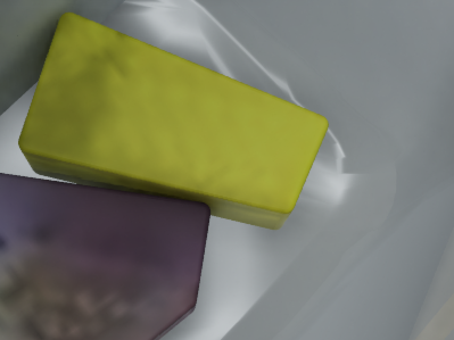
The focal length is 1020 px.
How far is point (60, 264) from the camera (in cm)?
20.1
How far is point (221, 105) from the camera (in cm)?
20.3
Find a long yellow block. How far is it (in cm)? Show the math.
Pixel: (126, 93)
Endpoints: (36, 85), (300, 194)
Span in the image = sqrt((300 - 36)^2 + (194 - 85)^2) = 286 px
Actual span: about 5.6 cm
Distance = focal length * actual span / span in the image = 1020 * 5.6 / 286 = 20.0 cm
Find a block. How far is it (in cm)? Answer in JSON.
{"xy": [79, 296], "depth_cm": 20.0}
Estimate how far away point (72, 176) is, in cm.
21.1
